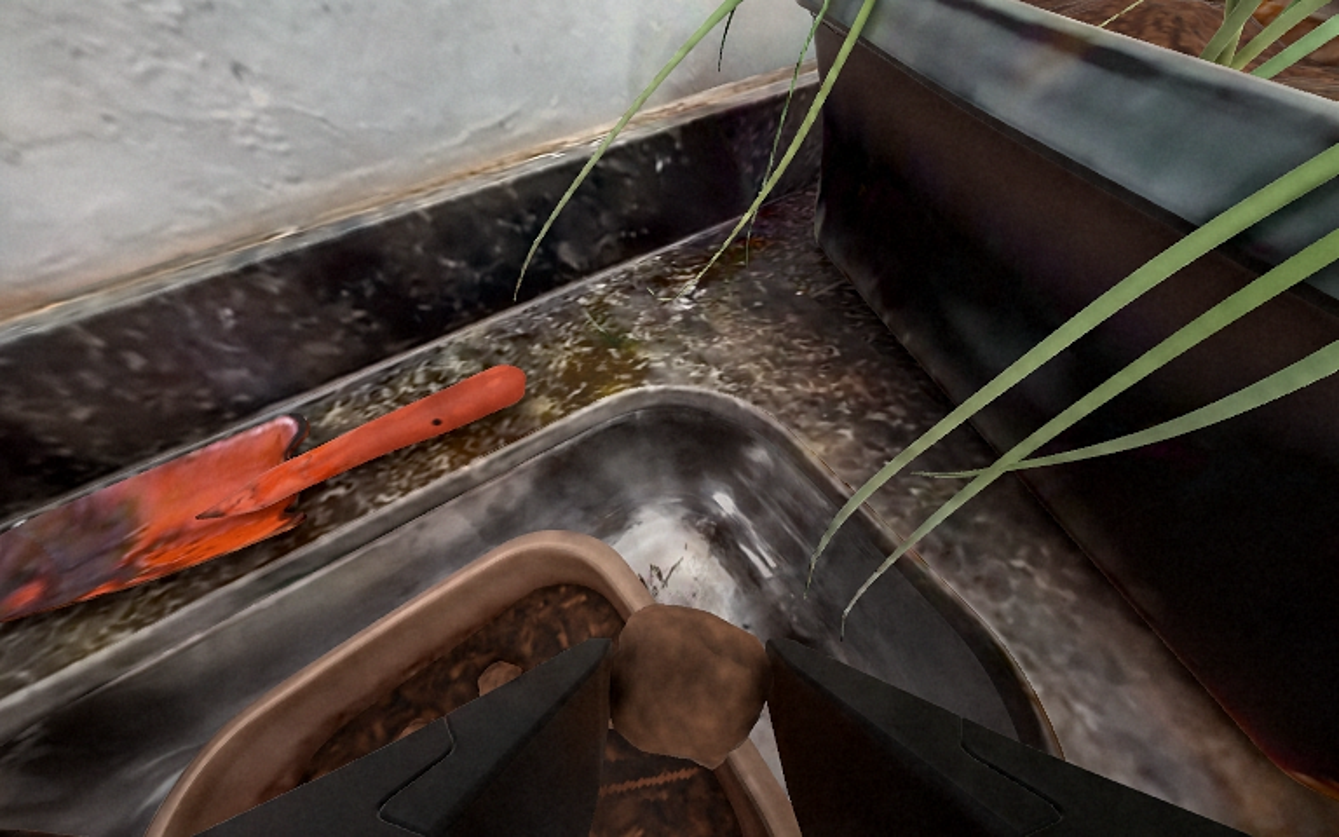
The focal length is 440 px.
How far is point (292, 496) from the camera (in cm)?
24.3
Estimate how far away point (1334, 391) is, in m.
0.11
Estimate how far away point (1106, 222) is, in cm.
14.1
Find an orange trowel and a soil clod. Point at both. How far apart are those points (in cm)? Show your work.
Orange trowel: pixel (248, 473), depth: about 25.1 cm
Soil clod: pixel (679, 689), depth: about 6.4 cm
Offset in the image plane: about 24.0 cm
Depth offset = 25.1 - 6.4 = 18.7 cm
Straight-line distance = sqrt(offset in the image plane^2 + depth offset^2) = sqrt(24.0^2 + 18.7^2) = 30.4 cm
